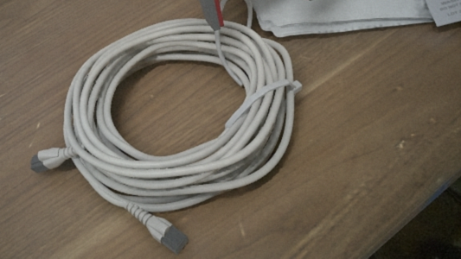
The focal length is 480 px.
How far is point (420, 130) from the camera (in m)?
0.332
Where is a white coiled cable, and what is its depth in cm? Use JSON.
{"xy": [165, 175], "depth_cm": 29.2}
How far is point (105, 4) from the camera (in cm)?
46.9
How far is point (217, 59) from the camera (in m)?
0.382
